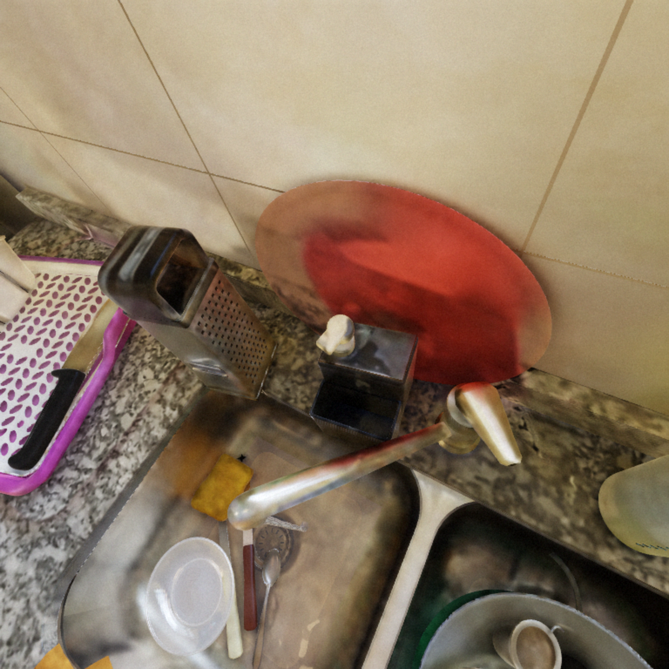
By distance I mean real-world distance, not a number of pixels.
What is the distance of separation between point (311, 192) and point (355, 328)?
5.24 inches

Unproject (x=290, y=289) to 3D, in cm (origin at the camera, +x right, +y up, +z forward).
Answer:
(-5.3, 5.4, 43.3)

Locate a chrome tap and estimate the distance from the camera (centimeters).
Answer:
(368, 461), 29.9 centimeters

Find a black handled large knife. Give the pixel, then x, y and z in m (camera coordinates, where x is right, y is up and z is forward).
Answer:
(44,421), at (-0.368, -0.110, 0.453)

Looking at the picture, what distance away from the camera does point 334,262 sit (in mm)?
361

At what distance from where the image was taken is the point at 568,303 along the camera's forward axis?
0.28 metres

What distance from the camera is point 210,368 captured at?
0.40 metres

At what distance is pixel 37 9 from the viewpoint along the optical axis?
0.970ft

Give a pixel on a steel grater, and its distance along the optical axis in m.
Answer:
[159,265], 0.279 m

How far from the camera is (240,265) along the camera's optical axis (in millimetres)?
511

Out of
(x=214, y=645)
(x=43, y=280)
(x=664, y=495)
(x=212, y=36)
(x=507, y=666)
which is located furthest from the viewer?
(x=43, y=280)

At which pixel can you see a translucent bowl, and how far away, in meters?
[192, 599], 0.485 meters

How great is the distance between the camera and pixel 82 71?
1.097 ft

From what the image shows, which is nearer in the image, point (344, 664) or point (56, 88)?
point (56, 88)

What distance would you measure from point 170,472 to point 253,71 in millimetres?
481

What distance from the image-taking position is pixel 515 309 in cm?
29.4

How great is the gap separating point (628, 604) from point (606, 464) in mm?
183

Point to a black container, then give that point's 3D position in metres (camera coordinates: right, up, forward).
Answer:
(381,371), at (0.044, -0.034, 0.328)

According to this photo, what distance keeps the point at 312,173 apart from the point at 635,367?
0.32m

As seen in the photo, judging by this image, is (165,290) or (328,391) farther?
(328,391)

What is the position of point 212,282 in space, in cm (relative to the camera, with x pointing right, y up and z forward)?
(-11.6, 4.9, 33.9)

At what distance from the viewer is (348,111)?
0.774ft
